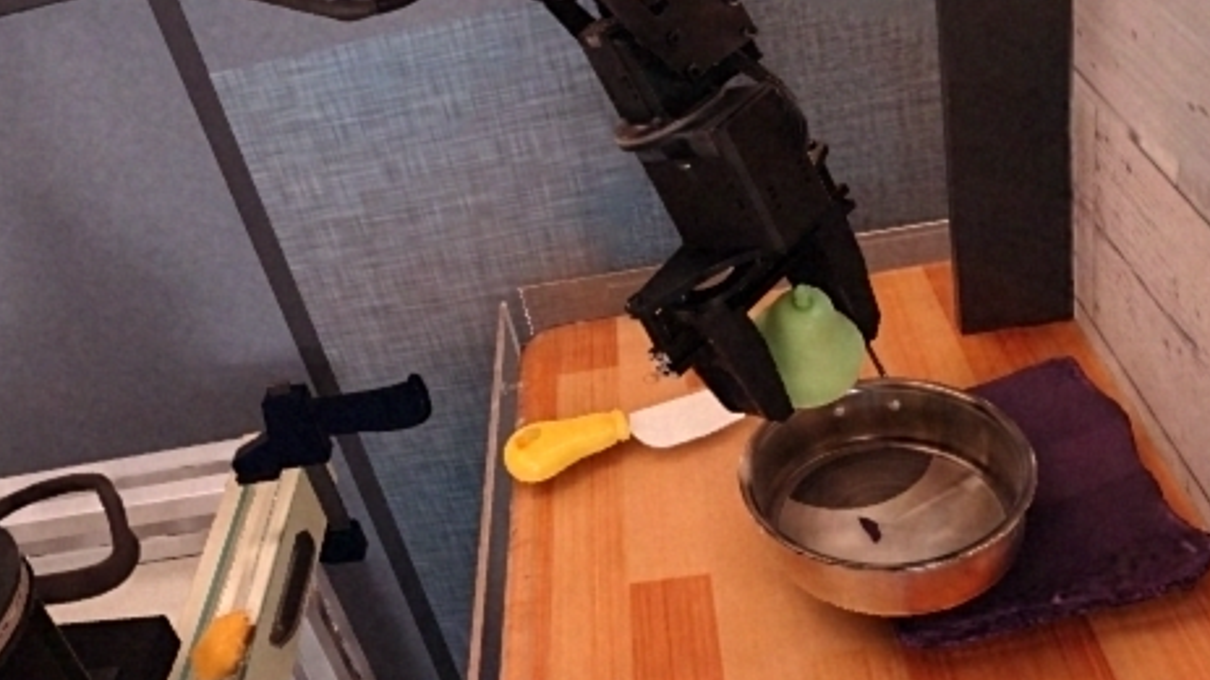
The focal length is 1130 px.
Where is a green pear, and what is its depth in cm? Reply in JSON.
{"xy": [795, 336], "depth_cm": 36.9}
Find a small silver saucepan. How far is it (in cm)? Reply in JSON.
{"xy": [895, 451], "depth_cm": 43.5}
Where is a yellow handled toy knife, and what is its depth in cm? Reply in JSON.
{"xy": [563, 448], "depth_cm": 48.3}
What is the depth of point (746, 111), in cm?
33.8
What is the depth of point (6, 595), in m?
0.371
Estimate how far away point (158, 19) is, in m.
0.557
